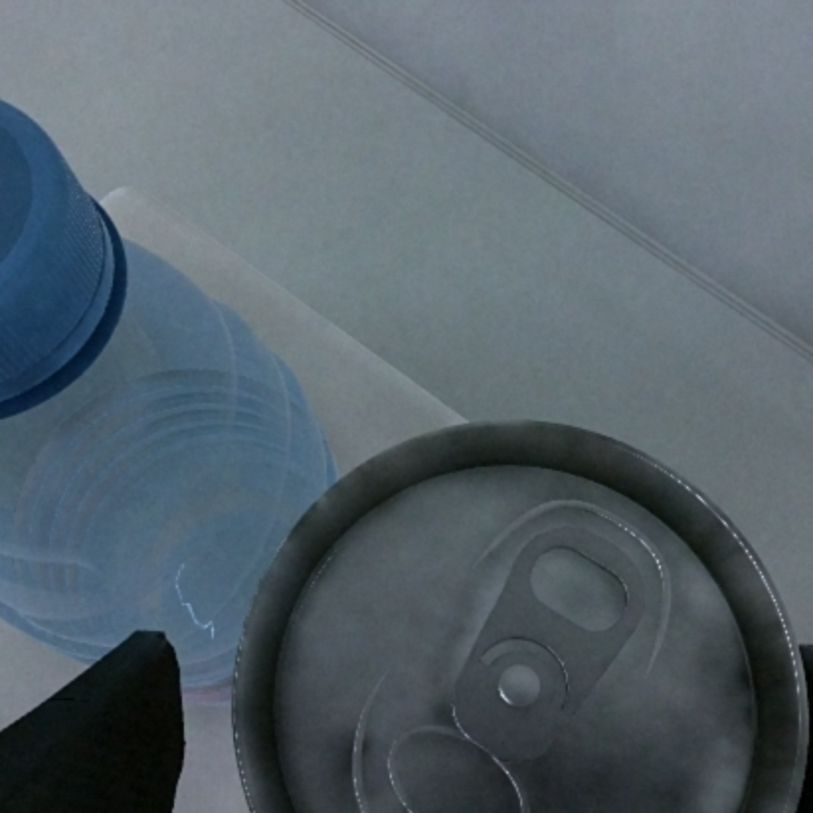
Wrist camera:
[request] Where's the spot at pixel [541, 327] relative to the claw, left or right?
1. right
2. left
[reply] 1
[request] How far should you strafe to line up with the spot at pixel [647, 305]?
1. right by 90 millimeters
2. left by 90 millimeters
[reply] 1
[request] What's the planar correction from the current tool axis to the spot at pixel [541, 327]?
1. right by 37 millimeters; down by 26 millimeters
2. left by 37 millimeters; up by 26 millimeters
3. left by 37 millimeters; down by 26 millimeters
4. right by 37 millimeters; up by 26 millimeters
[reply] 1
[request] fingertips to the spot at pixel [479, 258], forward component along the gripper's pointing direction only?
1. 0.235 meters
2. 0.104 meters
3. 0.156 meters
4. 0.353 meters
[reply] 4
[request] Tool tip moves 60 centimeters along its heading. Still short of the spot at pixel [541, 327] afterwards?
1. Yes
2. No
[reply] 2
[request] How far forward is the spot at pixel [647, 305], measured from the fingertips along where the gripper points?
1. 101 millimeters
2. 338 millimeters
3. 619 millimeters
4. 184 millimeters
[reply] 2
